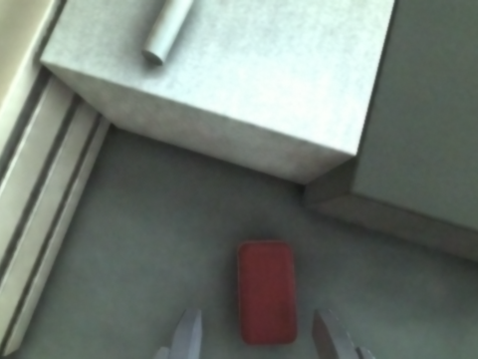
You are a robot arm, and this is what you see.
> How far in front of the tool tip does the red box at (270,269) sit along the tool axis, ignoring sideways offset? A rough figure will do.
I'd say 0.01 m.
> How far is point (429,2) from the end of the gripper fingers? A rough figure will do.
Roughly 0.14 m.
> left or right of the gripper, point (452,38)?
Right for point (452,38).
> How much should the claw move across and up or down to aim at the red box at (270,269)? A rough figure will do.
Needs 0.01 m to the right and 0.02 m up to point at the red box at (270,269).
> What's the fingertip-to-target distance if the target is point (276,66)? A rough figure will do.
That's about 0.10 m.
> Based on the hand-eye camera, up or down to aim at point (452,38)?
Needs to go up.
